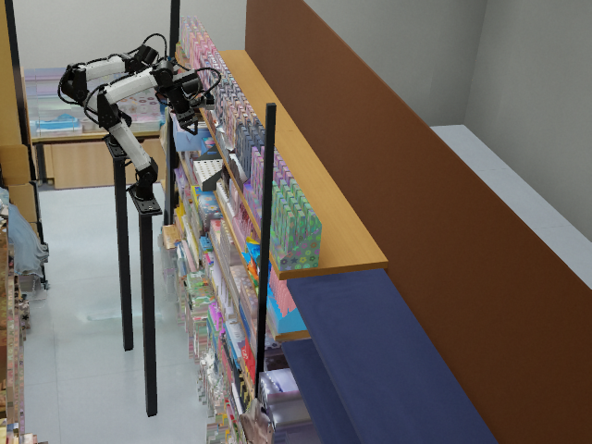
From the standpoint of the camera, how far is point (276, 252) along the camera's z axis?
228.5cm

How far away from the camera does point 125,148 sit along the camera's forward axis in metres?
2.839

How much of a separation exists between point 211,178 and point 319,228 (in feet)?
3.075

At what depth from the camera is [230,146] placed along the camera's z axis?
283.8 centimetres

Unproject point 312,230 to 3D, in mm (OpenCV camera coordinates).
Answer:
(45, 24, 2232)

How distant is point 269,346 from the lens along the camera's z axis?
255.3 cm

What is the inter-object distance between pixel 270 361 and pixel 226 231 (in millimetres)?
601

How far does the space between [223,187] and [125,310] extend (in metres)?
1.048

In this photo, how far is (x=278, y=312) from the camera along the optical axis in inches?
94.45

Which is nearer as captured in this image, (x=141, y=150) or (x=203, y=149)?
(x=141, y=150)

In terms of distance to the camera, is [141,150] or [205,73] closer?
[141,150]

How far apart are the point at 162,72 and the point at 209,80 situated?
1.424 feet

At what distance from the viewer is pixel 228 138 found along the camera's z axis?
2.870m

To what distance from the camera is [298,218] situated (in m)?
2.221

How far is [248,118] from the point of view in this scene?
107.03 inches

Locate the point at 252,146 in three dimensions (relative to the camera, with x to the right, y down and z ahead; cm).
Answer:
(-13.7, -24.0, 255.6)

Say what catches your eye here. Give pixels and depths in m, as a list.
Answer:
- dark display box (233, 164): 2.722 m
- green display box (304, 253): 2.260 m
- small dark carton (254, 131): 2.635 m

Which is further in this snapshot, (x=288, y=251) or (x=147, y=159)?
(x=147, y=159)
